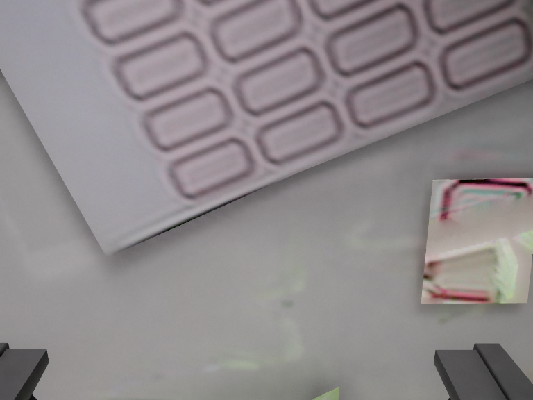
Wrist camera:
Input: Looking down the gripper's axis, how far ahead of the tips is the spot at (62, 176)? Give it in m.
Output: About 0.038 m.
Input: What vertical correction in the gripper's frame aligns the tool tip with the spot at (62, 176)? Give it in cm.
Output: Up 2.9 cm.
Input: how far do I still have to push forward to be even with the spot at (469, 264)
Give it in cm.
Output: About 4.1 cm.
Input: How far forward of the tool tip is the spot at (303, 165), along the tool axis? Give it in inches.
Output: About 1.6 in.
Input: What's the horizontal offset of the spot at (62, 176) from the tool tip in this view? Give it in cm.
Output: Left 4.9 cm.
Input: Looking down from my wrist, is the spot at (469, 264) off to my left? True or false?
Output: False.
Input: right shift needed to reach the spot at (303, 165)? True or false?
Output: True.
